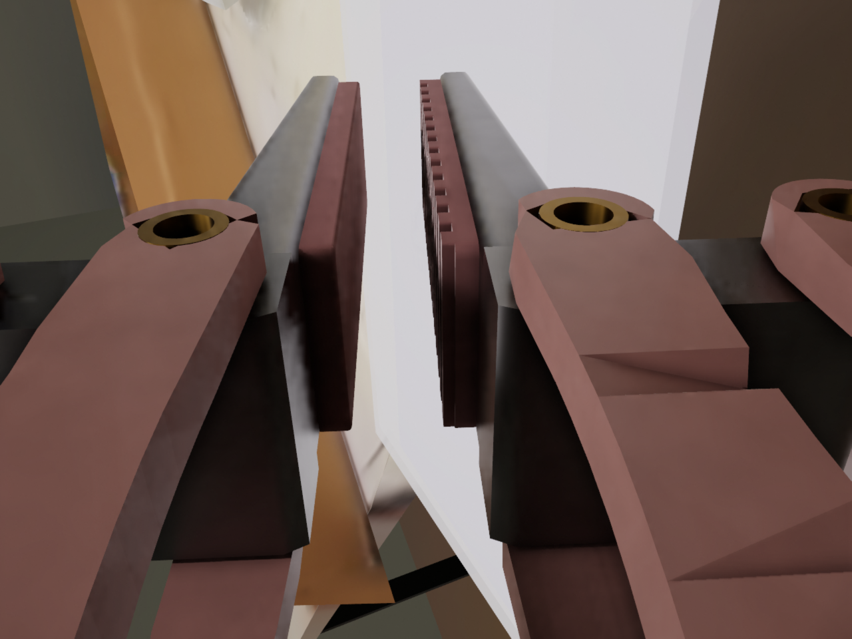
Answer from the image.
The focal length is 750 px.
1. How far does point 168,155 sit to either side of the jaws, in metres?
0.125 m to the left, more or less.
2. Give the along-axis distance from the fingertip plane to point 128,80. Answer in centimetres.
32.9 cm forward.
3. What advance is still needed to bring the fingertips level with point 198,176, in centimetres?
28.7 cm from the fingertips.
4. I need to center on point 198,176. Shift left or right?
Pretty sure it's left.
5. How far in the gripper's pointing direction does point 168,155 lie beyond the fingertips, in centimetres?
Roughly 29.5 cm ahead of the tips.
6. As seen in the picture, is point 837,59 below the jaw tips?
No.
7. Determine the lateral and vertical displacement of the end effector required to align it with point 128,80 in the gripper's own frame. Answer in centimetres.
Shift 15.0 cm to the left and 6.7 cm down.
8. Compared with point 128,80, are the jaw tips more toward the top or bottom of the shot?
The jaw tips are nearer the bottom of the shot than point 128,80.
